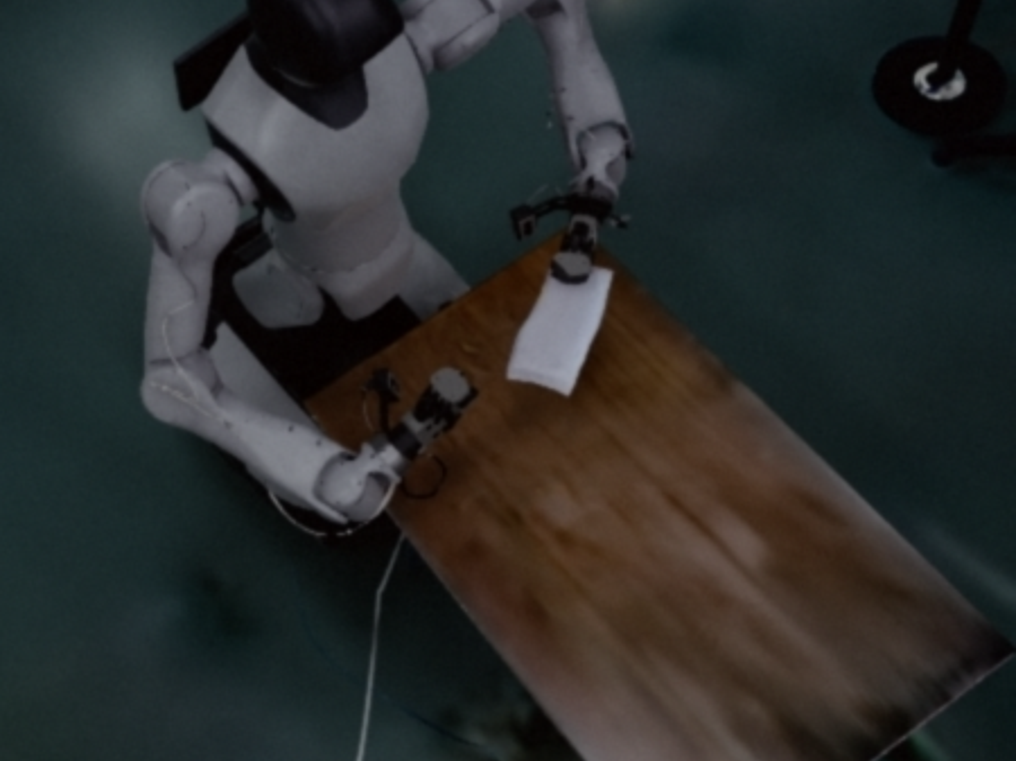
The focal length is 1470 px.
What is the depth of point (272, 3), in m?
1.821
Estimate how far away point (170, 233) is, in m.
2.092
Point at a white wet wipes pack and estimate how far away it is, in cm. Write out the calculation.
Location: (545, 344)
Endpoints: (531, 312), (591, 338)
Size in pixels = √((591 - 531)² + (338 - 312)²) = 65 px
Physical size ≈ 10.6 cm
Depth = focal length × physical size / size in pixels = 1470 × 10.6 / 65 = 239.7 cm
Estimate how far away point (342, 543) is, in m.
3.126
